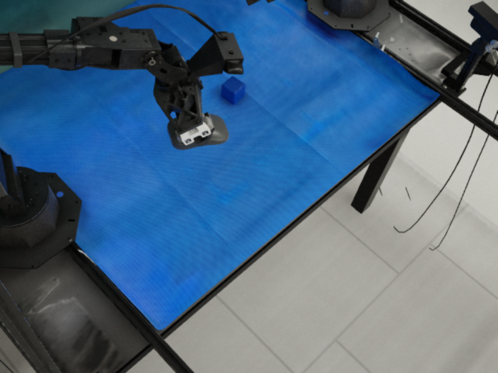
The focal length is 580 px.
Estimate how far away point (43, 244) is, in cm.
104.8
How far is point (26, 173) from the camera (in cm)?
103.5
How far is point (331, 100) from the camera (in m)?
1.327
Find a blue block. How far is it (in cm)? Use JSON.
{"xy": [231, 94], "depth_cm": 127.8}
